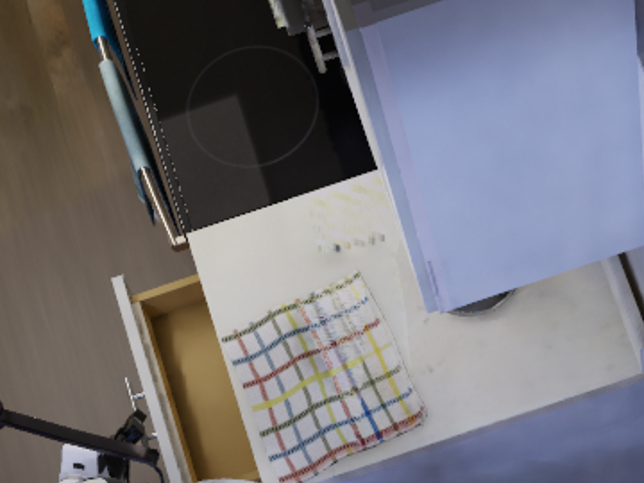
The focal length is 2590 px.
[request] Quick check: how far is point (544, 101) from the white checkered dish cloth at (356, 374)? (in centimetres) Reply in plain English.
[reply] distance from point (544, 101) to the white checkered dish cloth at (356, 374) is roughly 111 cm
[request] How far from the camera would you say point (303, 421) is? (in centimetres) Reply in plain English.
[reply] From the lens, point (303, 421) is about 416 cm away.
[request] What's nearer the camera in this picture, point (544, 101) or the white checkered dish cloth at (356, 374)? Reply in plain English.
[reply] Comparing how far point (544, 101) and the white checkered dish cloth at (356, 374) are from the camera, the nearer is point (544, 101).
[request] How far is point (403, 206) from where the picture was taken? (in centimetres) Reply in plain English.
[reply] In camera coordinates, point (403, 206) has a depth of 333 cm.
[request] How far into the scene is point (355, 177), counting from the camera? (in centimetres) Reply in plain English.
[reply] The range from the camera to point (355, 177) is 431 cm.
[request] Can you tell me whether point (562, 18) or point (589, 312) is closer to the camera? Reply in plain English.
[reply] Comparing how far point (562, 18) and point (589, 312) are from the camera, the nearer is point (562, 18).
